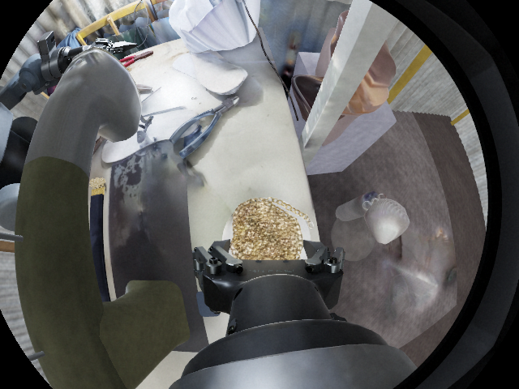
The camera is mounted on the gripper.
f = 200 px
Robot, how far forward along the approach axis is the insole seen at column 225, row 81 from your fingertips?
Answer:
5.7 inches
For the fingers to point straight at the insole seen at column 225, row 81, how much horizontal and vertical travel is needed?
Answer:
3.1 inches left, then 11.4 inches up
